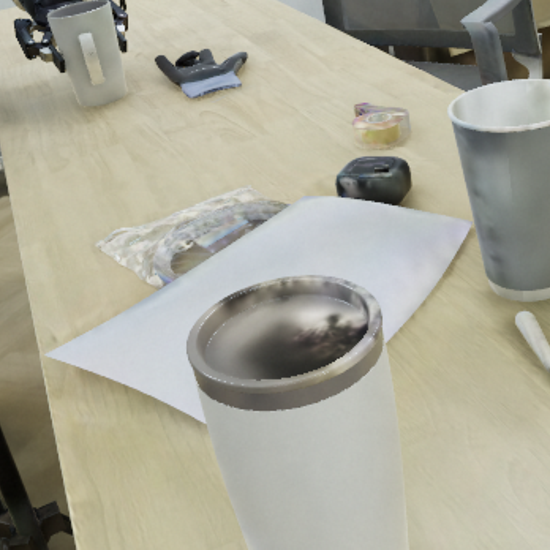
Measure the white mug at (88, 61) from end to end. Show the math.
Real span ≈ 14.6 cm
Edges: (77, 3), (97, 105)
Span in the image = √((97 - 77)² + (105 - 3)²) = 104 px
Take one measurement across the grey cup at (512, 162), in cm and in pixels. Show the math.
Real span ≈ 15.4 cm
Edges: (502, 296), (519, 79)
Span in the image = √((519 - 502)² + (296 - 79)²) = 218 px
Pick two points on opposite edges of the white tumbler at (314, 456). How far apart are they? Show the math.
Real span ≈ 7.5 cm
Edges: (223, 476), (399, 438)
Span in the image = √((399 - 223)² + (476 - 438)²) = 180 px
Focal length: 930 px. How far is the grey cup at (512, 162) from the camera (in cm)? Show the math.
Depth = focal length × real span / span in the image = 930 × 15.4 / 218 = 65.7 cm
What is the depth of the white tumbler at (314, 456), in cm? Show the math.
Depth = focal length × real span / span in the image = 930 × 7.5 / 180 = 38.8 cm
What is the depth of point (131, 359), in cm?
64.0
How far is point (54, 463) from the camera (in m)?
1.67
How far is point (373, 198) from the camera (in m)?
0.81
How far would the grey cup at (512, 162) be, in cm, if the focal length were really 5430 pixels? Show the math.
Depth = focal length × real span / span in the image = 5430 × 15.4 / 218 = 383.6 cm
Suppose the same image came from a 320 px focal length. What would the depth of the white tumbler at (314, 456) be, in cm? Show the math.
Depth = focal length × real span / span in the image = 320 × 7.5 / 180 = 13.3 cm
